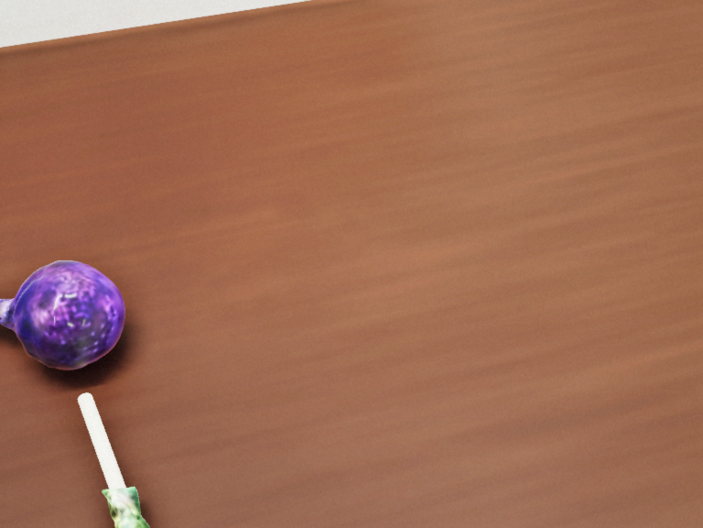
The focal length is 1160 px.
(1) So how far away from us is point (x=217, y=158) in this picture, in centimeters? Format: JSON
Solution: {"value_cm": 32.9}
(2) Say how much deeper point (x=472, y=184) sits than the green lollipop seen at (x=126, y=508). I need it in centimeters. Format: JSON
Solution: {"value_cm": 7.2}
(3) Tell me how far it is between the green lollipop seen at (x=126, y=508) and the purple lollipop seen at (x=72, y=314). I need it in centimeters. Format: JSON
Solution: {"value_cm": 4.7}
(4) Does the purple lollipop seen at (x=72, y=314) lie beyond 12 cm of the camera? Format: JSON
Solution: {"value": true}
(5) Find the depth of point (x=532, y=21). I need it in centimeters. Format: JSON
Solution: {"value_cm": 36.6}
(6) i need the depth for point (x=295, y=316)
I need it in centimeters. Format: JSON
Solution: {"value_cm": 29.9}
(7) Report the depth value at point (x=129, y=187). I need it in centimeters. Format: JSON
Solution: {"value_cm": 32.2}
